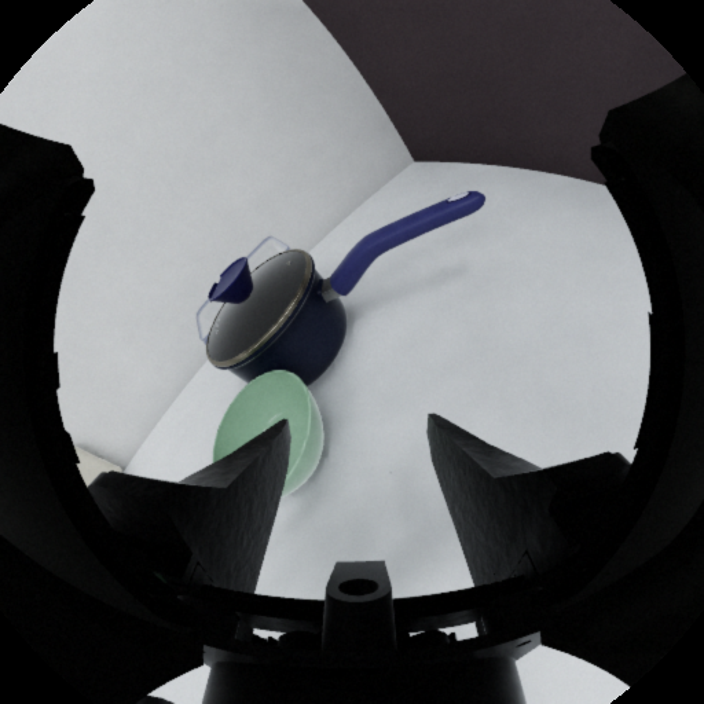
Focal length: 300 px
Q: quick q: the dark blue saucepan at pixel (310,336) farther from cam than pixel (407,594)? Return JSON.
A: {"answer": true}
Q: Distance of the pot lid at pixel (249,304) from the lens, in mm? Return JSON.
A: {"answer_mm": 291}
Q: What's the depth of pixel (514,431) in this frame, in mm? Return JSON.
A: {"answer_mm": 187}
Q: Let me know the depth of pixel (256,542). Use mm. Return JSON.
A: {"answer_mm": 82}
